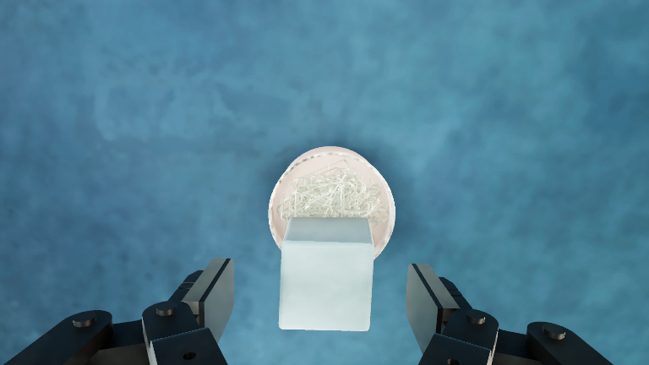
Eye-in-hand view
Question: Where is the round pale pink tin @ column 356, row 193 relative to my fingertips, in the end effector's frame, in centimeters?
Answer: 1.7 cm right, 2.8 cm up and 3.8 cm forward

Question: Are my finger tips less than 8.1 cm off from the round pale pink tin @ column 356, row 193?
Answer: yes

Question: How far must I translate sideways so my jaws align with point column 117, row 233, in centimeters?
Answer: 11.7 cm left

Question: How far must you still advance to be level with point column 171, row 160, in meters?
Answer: approx. 0.075 m

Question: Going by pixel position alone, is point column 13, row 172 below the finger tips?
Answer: no

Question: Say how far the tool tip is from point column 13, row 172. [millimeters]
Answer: approx. 190 mm

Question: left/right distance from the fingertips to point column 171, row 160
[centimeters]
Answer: 8.3 cm left

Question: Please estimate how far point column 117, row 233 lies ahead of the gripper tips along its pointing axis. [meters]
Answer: approx. 0.076 m

